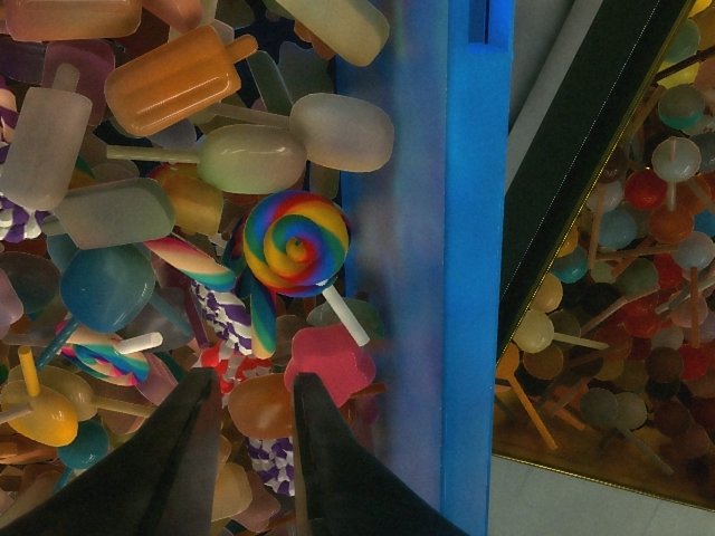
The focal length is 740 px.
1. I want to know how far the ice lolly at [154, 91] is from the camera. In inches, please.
About 5.8 inches.
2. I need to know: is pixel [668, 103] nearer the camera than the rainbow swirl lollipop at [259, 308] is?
no
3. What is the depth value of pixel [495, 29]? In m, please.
It's 0.127 meters away.
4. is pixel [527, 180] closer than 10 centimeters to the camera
no
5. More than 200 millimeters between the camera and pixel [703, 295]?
yes
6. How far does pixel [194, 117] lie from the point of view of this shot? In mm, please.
The depth is 183 millimeters.
